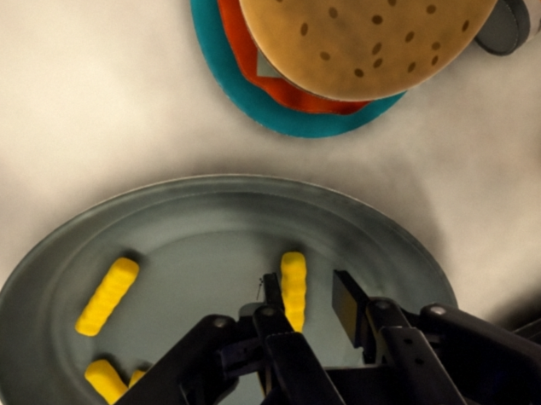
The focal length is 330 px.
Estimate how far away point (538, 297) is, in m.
0.22
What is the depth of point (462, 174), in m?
0.17
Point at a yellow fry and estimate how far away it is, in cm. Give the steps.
Pixel: (91, 317)
Opposite edges: (96, 290), (117, 304)
Apparent size = sqrt((117 - 96)^2 + (304 - 290)^2) = 25 px
Actual size ≈ 1.2 cm
Depth = focal length * actual size / apparent size = 330 * 1.2 / 25 = 15.8 cm
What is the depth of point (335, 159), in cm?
16.2
